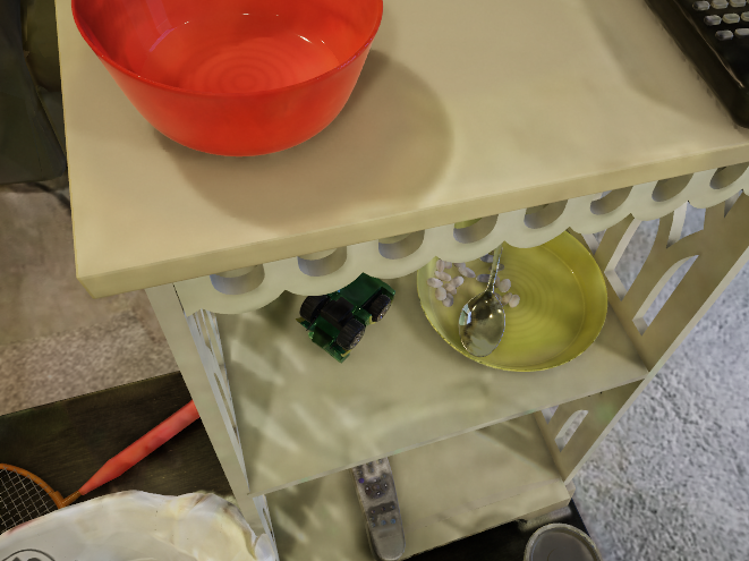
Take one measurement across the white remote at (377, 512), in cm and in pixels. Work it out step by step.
True span ≈ 4.5 cm
Opposite edges: (362, 517), (398, 507)
Span in the image = sqrt((398 - 362)^2 + (517 - 507)^2) = 37 px
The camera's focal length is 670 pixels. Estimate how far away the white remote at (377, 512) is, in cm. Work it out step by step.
Depth = focal length * true span / span in the image = 670 * 4.5 / 37 = 81.5 cm
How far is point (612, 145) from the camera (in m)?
0.306
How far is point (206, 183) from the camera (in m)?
0.269
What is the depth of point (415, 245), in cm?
34.1
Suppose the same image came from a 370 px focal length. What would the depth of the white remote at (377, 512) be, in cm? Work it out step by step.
Depth = focal length * true span / span in the image = 370 * 4.5 / 37 = 45.0 cm
